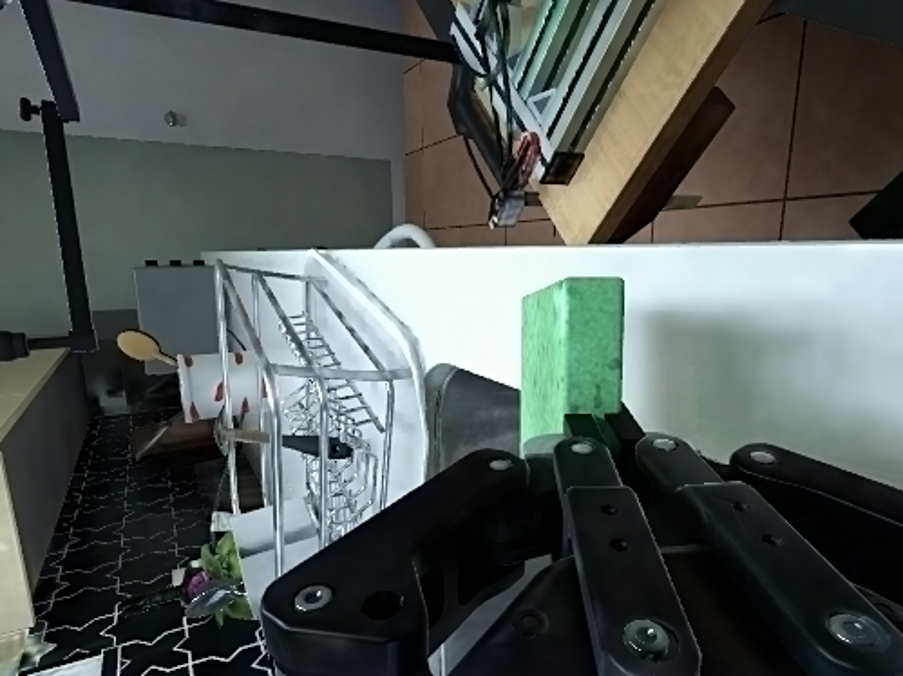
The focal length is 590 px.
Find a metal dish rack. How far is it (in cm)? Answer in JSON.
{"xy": [324, 375], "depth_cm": 47.9}
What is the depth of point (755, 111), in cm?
117.6
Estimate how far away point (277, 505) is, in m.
0.48
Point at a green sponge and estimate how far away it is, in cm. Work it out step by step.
Location: (574, 355)
Edges: (572, 276), (572, 413)
Size in pixels = 413 − 276 = 137 px
Physical size ≈ 3.4 cm
Depth = focal length × physical size / size in pixels = 590 × 3.4 / 137 = 14.6 cm
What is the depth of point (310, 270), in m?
0.75
